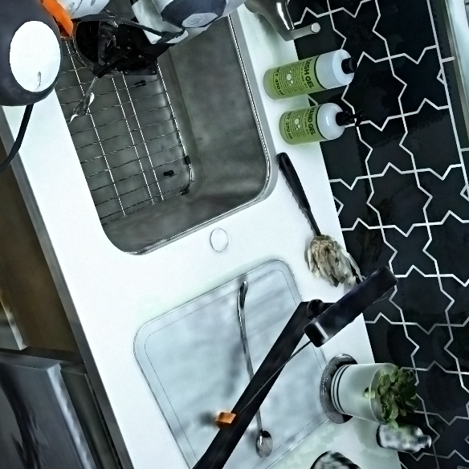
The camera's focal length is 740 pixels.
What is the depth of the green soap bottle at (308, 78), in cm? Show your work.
Physical size ≈ 6.2 cm
Endpoints: (304, 59), (312, 93)
Size in the image = sqrt((312 - 304)^2 + (93 - 59)^2) = 35 px
Depth = focal length * physical size / size in the image = 740 * 6.2 / 35 = 131.1 cm
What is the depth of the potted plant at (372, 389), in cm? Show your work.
Physical size ≈ 17.5 cm
Endpoints: (332, 378), (416, 402)
Size in the image = sqrt((416 - 332)^2 + (402 - 378)^2) = 87 px
Depth = focal length * physical size / size in the image = 740 * 17.5 / 87 = 148.9 cm
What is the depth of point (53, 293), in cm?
117.3
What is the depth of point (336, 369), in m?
1.528
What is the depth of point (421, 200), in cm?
140.5
